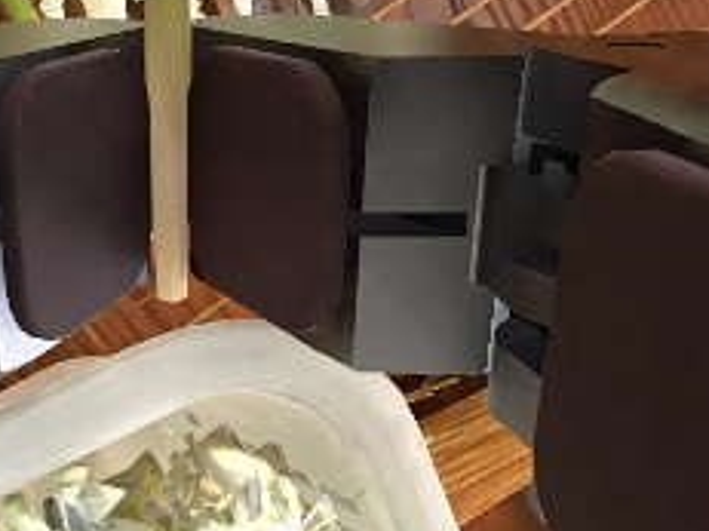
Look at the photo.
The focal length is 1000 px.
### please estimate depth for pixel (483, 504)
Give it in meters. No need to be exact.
I'd estimate 0.36 m.

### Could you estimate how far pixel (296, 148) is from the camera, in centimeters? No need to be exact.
The depth is 11 cm.

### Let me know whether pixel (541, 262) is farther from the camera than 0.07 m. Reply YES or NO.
YES

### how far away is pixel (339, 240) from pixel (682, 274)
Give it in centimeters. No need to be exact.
That's roughly 5 cm.

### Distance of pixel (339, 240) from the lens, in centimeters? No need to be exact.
About 11 cm from the camera.

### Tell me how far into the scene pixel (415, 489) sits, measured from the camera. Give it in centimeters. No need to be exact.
About 22 cm from the camera.

